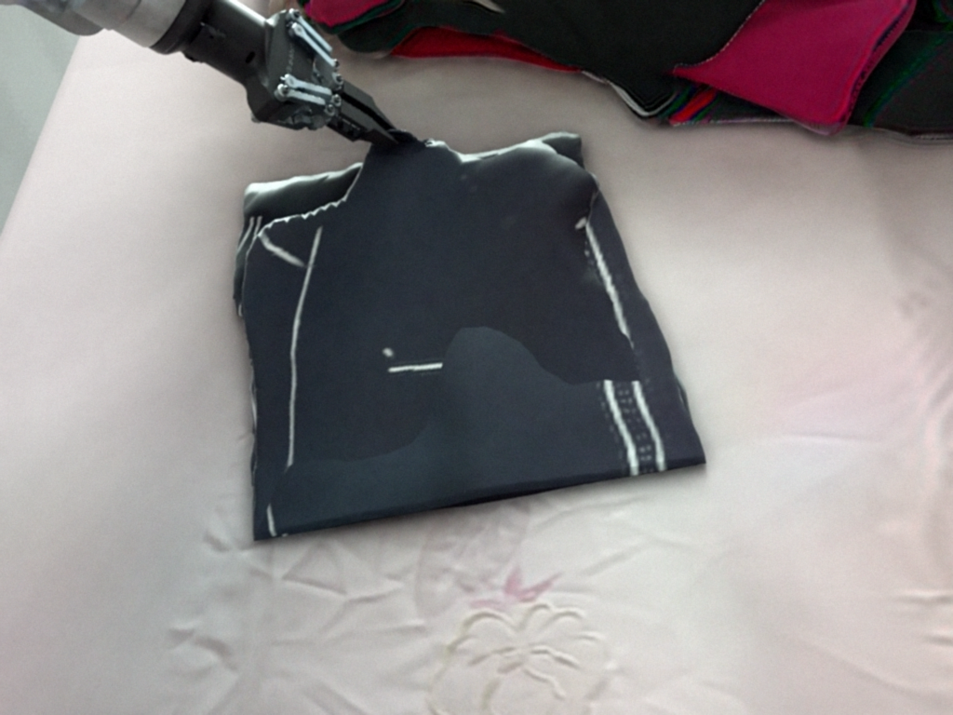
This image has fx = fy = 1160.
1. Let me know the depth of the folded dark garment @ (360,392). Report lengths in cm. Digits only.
78.6
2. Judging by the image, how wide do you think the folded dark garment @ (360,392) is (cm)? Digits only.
27.9
